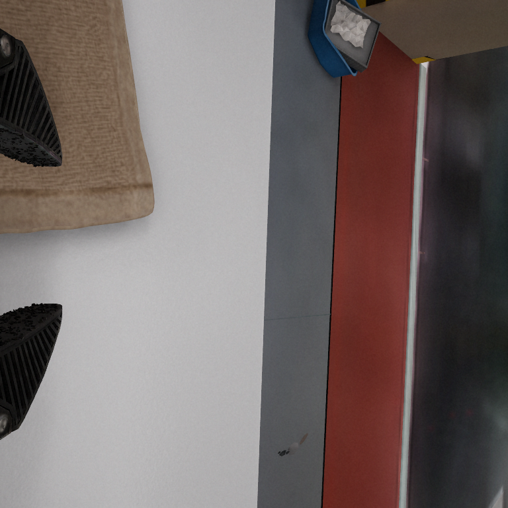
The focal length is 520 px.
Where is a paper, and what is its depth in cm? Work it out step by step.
Pixel: (356, 26)
Endpoints: (334, 15), (364, 35)
Size in the image = sqrt((364 - 334)**2 + (35 - 15)**2) = 36 px
Real size ~ 13.8 cm
Distance from the camera = focal length * real size / size in the image = 520 * 13.8 / 36 = 199.3 cm
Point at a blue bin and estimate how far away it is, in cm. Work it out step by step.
Pixel: (321, 43)
Endpoints: (312, 4), (341, 76)
Size in the image = sqrt((341 - 312)**2 + (76 - 4)**2) = 78 px
Real size ~ 27.3 cm
Distance from the camera = focal length * real size / size in the image = 520 * 27.3 / 78 = 182.0 cm
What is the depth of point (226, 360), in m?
0.35
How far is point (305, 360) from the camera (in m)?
1.93
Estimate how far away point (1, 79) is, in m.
0.14
